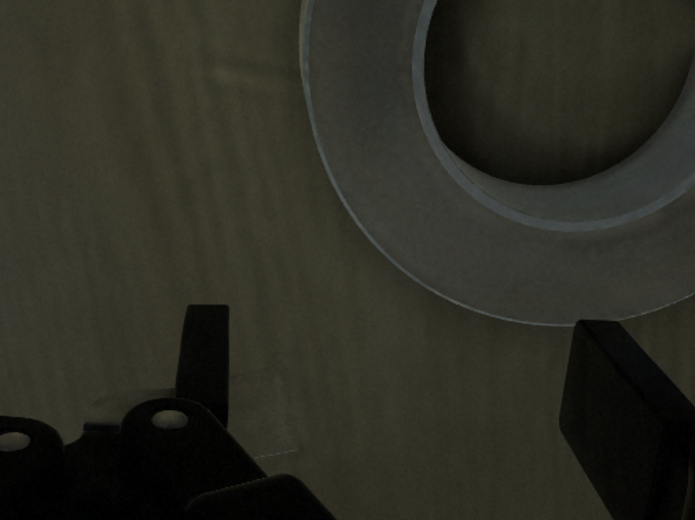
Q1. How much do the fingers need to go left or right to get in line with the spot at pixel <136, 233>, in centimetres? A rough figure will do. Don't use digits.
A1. left five centimetres

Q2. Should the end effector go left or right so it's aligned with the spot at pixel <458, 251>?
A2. right

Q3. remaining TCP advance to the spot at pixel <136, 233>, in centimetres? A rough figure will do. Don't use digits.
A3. ten centimetres

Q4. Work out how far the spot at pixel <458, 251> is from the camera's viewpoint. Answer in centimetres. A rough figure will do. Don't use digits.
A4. twenty-four centimetres

